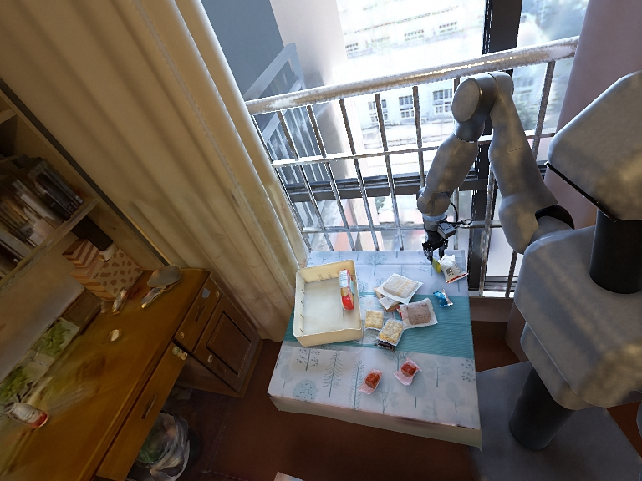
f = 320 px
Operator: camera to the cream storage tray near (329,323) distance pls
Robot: 1243 mm.
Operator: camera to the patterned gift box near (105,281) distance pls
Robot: 1503 mm.
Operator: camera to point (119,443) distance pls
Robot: 1128 mm.
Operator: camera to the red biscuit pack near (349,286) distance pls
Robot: 1267 mm.
